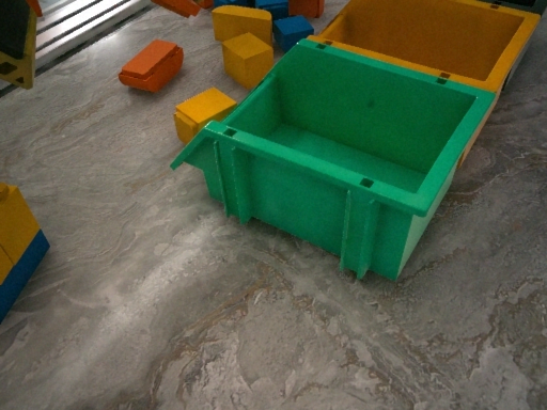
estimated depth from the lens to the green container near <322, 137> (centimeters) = 42
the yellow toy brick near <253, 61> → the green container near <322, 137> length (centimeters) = 10
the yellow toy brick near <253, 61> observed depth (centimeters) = 46
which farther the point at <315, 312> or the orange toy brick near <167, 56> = orange toy brick near <167, 56>
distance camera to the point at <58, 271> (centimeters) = 34
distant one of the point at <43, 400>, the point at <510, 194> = point at <510, 194>
